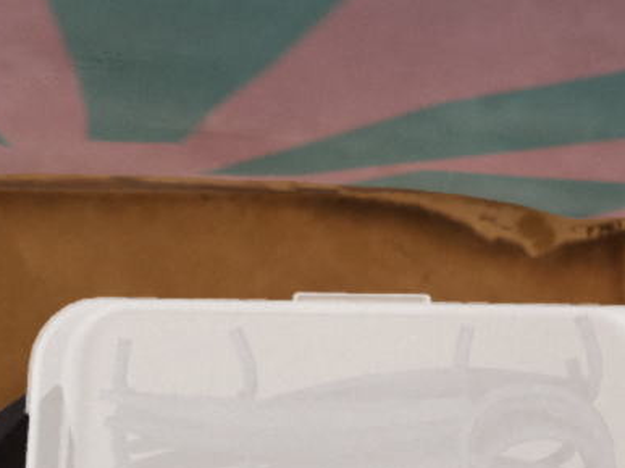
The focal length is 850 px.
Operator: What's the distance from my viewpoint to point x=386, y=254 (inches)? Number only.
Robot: 5.3
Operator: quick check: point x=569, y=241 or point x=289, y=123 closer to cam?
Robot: point x=289, y=123
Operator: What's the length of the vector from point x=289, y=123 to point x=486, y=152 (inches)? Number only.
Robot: 0.9
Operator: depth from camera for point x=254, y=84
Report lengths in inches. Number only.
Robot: 3.1
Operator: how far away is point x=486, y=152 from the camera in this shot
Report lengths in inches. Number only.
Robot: 3.8
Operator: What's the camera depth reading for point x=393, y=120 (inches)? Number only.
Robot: 3.5
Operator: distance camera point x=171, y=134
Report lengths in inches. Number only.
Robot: 3.8
